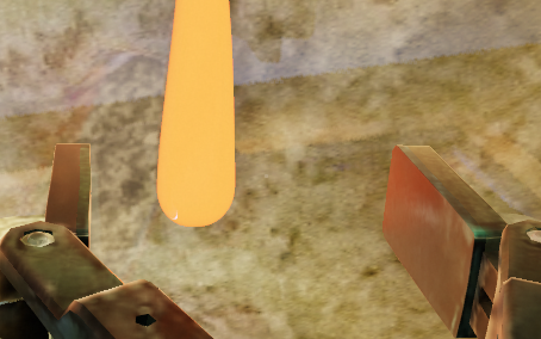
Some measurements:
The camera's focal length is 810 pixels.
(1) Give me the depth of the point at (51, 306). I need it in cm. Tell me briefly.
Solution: Looking through the camera, the point at (51, 306) is about 10.2 centimeters away.
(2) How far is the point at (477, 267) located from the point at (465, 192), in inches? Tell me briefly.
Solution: Going straight from the point at (477, 267) to the point at (465, 192) covers 0.6 inches.
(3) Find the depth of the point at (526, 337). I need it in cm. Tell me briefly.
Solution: The distance between the lens and the point at (526, 337) is 10.1 centimeters.
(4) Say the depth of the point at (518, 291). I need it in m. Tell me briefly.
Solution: The point at (518, 291) lies at roughly 0.109 meters from the camera.
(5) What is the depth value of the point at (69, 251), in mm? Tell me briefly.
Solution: From the lens, the point at (69, 251) is about 113 millimeters away.
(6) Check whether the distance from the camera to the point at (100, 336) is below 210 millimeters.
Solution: yes
